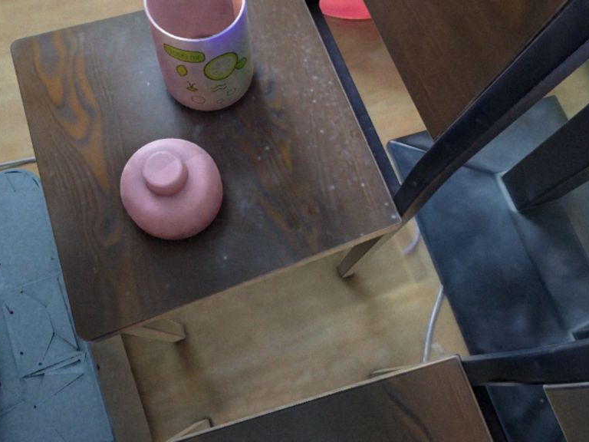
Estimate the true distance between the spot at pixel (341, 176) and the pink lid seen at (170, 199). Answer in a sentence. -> It's about 199 millimetres.
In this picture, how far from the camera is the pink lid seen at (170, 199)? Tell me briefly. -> About 497 millimetres from the camera.
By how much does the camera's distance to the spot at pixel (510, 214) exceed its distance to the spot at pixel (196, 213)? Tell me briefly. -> Estimated 442 millimetres.
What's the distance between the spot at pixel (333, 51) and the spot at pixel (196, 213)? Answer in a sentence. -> It's about 304 millimetres.
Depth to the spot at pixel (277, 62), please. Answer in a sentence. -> That's 617 millimetres.
